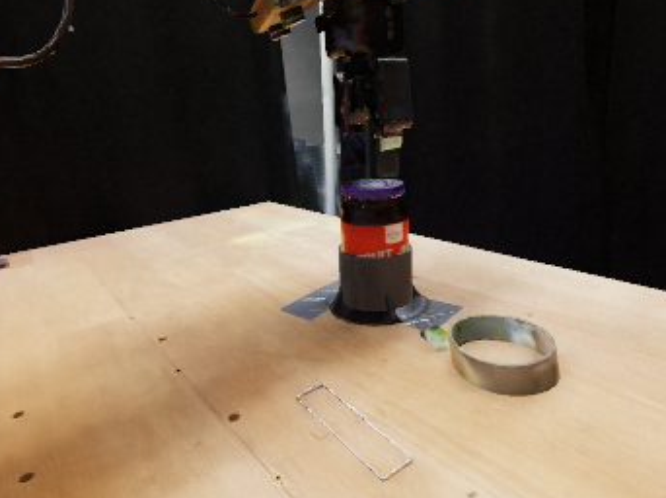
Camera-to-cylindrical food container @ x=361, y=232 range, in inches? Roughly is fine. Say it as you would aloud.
Eighteen inches.
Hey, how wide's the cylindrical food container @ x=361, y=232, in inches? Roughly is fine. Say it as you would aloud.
Three inches.
